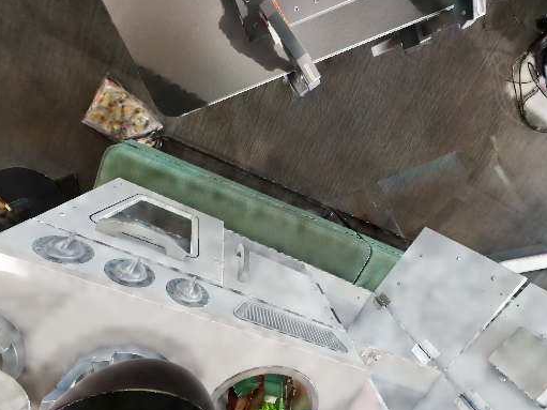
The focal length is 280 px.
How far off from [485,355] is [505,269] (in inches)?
7.04

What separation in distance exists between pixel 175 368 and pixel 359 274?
677 mm

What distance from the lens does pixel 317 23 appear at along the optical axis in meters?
0.349

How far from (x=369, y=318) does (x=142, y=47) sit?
80.2 cm

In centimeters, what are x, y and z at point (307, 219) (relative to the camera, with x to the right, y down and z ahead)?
(10.2, 4.6, 80.6)

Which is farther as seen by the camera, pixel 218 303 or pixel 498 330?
pixel 498 330

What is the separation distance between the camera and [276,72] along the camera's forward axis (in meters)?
0.362

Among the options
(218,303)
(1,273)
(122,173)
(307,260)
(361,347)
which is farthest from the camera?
(307,260)

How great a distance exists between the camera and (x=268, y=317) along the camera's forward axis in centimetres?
40.7

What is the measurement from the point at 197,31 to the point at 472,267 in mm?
704

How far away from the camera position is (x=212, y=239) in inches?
22.21

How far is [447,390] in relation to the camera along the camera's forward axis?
51.7 centimetres

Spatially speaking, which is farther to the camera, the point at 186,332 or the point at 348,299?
the point at 348,299

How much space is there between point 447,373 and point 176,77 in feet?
2.345

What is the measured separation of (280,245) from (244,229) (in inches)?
4.45

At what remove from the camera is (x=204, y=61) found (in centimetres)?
35.1

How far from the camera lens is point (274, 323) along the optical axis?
0.399 m

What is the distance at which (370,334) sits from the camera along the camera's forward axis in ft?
2.462

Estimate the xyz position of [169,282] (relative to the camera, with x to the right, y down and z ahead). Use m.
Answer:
(-0.137, 0.103, 0.372)

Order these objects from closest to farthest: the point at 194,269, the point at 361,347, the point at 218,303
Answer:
1. the point at 218,303
2. the point at 194,269
3. the point at 361,347

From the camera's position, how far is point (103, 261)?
0.347 m

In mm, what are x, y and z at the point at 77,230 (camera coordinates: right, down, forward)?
(-257, 35, 377)

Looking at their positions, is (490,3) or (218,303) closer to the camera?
(218,303)
